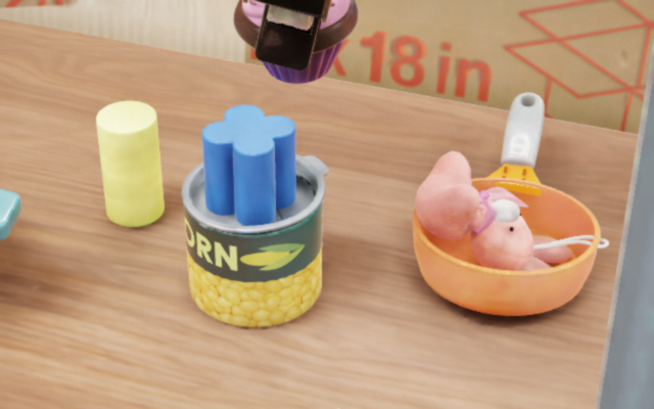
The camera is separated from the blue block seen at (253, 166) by 55.2 cm.
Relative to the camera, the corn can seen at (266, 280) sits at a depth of 57.6 cm.
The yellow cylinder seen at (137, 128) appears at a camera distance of 62.2 cm.
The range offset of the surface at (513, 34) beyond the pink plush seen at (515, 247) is 16.0 cm.
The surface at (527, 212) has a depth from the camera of 65.0 cm.
